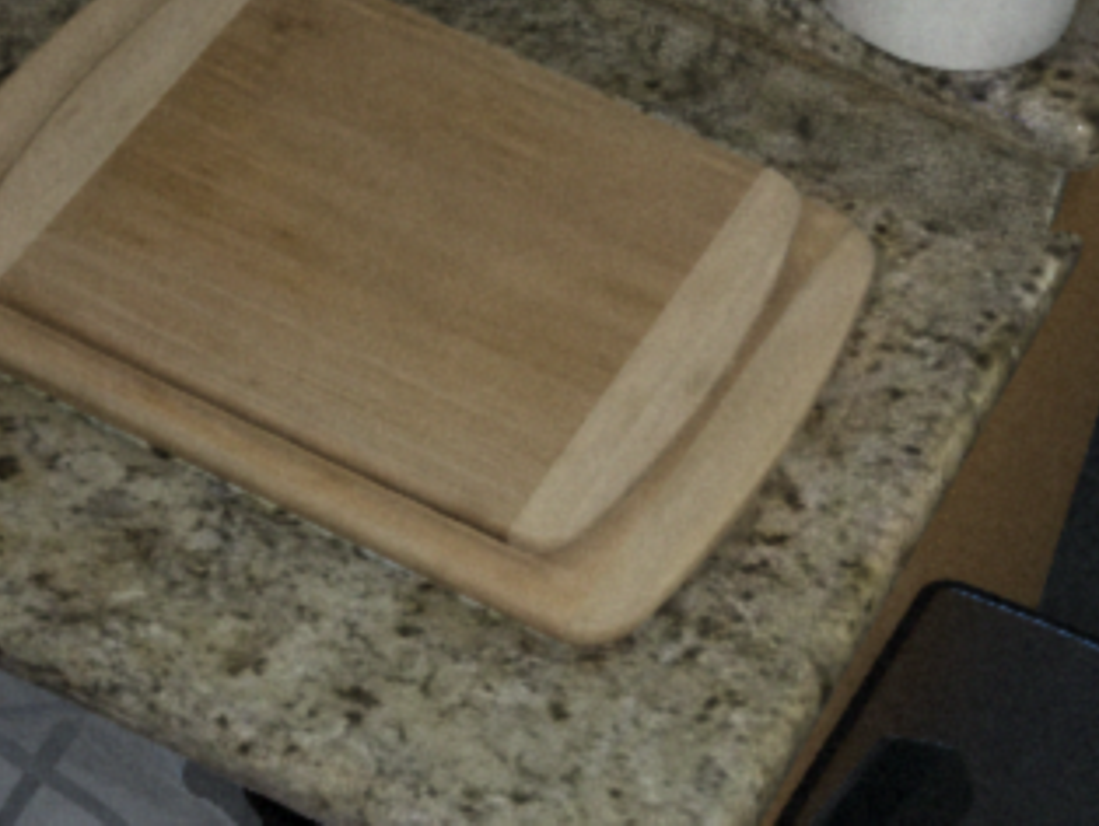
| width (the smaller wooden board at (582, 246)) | 0.4 meters |
